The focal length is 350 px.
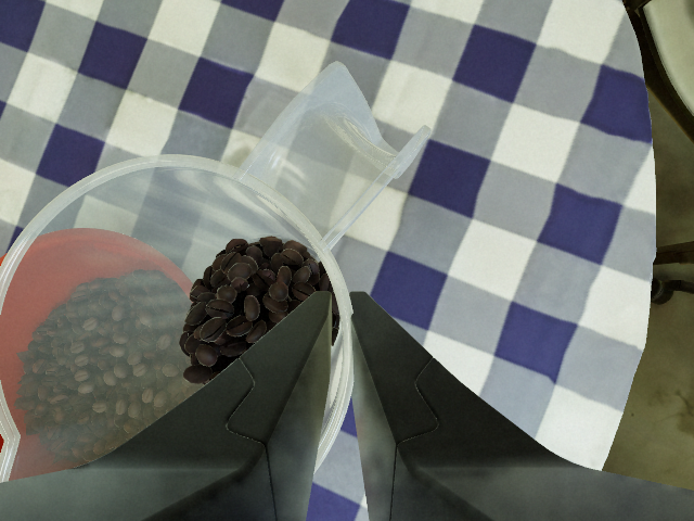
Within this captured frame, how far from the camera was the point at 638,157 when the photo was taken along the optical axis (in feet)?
0.727

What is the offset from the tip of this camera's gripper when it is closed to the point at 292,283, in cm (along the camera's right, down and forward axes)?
(-1.9, -0.4, 5.0)

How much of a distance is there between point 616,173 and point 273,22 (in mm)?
251

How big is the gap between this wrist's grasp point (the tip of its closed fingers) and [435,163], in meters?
0.174

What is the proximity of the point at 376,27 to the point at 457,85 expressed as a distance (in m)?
0.068

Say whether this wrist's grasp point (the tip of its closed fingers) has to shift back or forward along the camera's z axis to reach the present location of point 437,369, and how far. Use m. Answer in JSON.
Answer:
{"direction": "back", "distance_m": 0.039}

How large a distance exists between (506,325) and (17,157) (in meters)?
0.368

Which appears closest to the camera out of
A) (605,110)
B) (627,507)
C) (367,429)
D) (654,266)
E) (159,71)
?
(627,507)

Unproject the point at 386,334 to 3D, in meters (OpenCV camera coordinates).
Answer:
(0.007, 0.013, 0.062)

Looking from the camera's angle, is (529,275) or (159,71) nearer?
(529,275)

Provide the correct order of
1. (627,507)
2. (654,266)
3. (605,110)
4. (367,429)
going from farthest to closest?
(654,266)
(605,110)
(367,429)
(627,507)

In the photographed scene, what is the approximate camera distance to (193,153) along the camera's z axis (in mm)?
247

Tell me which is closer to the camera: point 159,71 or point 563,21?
point 563,21

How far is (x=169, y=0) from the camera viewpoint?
0.829 ft

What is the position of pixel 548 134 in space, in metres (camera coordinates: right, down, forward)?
(0.131, -0.082, 0.227)

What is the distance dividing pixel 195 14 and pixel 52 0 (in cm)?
11.3

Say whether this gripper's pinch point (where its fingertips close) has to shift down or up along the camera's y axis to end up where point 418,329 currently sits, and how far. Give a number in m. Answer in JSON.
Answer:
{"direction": "down", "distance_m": 0.033}

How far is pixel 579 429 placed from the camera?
22.0 centimetres

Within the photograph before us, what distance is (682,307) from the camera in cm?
90.1

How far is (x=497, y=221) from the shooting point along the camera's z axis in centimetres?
22.8

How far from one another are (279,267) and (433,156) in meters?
0.145

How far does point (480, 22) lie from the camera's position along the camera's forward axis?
0.765 feet

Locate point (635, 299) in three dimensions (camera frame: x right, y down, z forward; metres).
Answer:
(0.181, 0.024, 0.218)

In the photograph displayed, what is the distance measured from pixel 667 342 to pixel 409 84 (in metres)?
1.080

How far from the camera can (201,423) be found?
4.0 cm

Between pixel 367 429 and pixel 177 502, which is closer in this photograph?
pixel 177 502

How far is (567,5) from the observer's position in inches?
9.00
